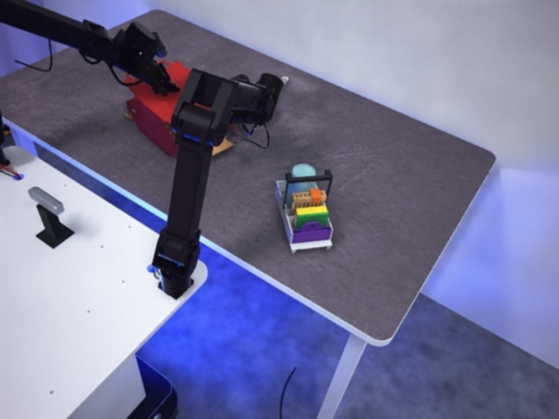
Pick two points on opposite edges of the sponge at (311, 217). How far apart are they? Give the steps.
Physical span ≈ 7.9 cm
Edges: (293, 219), (328, 216)
Apparent span = sqrt((328 - 293)^2 + (219 - 216)^2) = 35 px
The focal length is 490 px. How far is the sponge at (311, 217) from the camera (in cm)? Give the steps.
Distance from the camera = focal length * physical span / apparent span = 490 * 7.9 / 35 = 110.6 cm
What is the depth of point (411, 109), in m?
1.544
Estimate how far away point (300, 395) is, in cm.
167.5
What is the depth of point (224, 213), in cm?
119.7
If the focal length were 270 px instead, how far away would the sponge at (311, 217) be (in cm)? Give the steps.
Distance from the camera = focal length * physical span / apparent span = 270 * 7.9 / 35 = 60.9 cm
